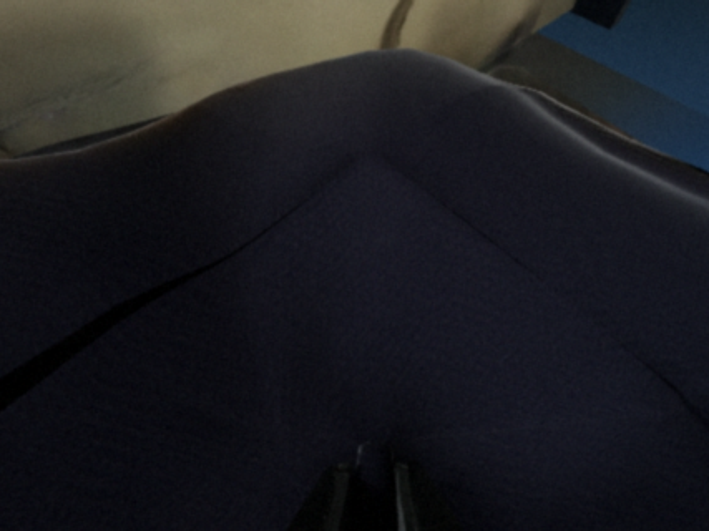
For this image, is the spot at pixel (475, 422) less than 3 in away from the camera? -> no
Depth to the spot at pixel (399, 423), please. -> The spot at pixel (399, 423) sits 4.1 in from the camera.
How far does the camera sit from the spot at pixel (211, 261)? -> Measured from the camera, the spot at pixel (211, 261) is 5.2 in away.
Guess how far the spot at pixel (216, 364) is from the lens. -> The distance between the lens and the spot at pixel (216, 364) is 4.4 in.
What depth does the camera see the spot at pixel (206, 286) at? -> The z-distance from the camera to the spot at pixel (206, 286) is 4.9 in.
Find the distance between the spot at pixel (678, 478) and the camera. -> The range from the camera to the spot at pixel (678, 478) is 4.7 in.
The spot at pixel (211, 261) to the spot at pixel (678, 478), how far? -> The vector from the spot at pixel (211, 261) to the spot at pixel (678, 478) has a length of 6.4 in.
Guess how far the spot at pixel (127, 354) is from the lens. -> Relative to the camera, the spot at pixel (127, 354) sits at a depth of 4.3 in.
